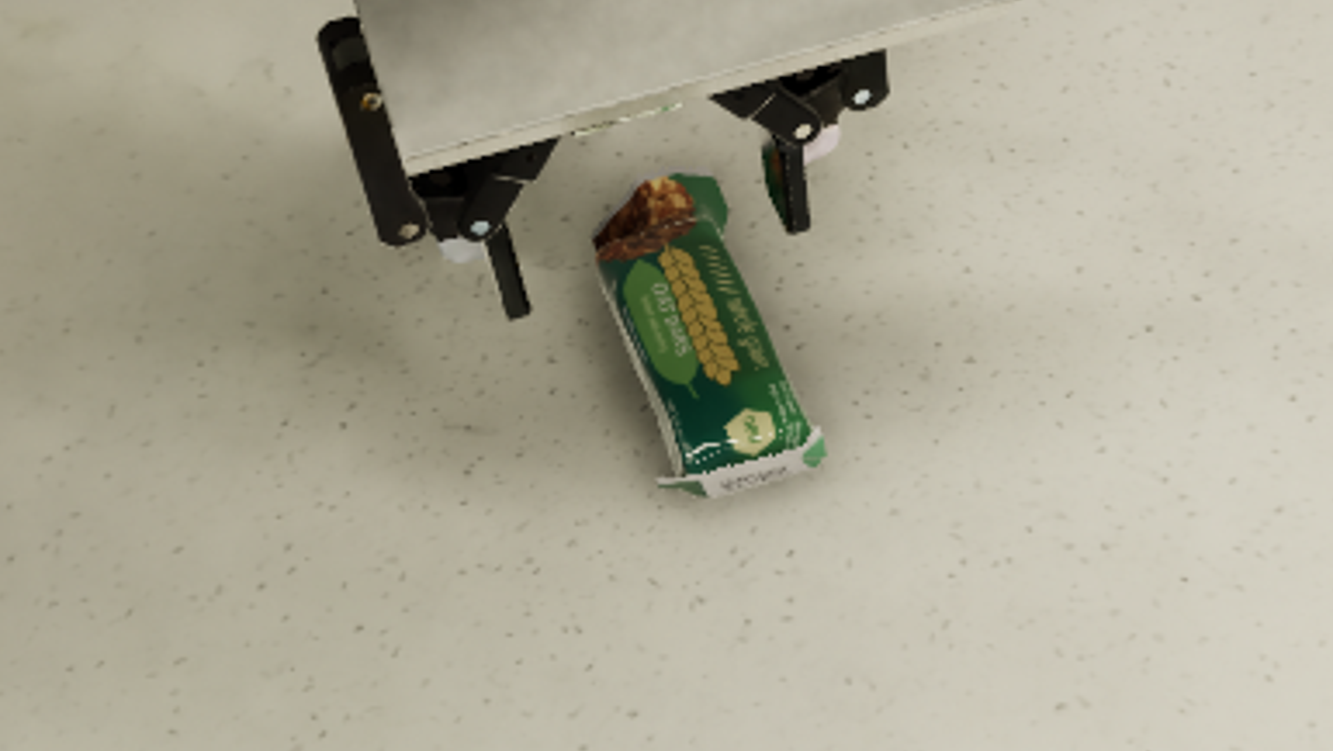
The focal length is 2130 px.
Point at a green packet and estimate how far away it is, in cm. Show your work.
Location: (673, 288)
Edges: (626, 350), (758, 312)
Size in pixels = √((758 - 626)² + (350 - 312)²) = 137 px
True size ≈ 4.3 cm
Distance = focal length × true size / size in pixels = 2130 × 4.3 / 137 = 66.9 cm
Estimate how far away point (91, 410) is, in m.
0.665
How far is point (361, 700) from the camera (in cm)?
59.3
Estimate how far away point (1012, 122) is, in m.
0.730
